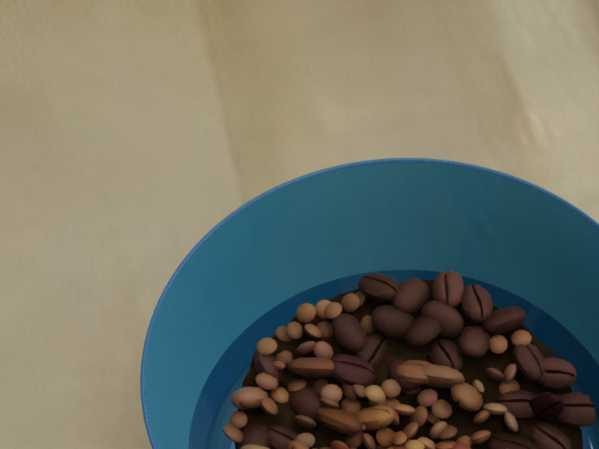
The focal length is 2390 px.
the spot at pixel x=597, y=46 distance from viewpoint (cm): 65.0
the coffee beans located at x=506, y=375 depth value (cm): 57.1
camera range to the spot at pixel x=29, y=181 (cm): 62.6
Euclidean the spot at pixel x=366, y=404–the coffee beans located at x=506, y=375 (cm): 3.4
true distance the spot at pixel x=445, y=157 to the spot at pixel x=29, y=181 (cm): 10.9
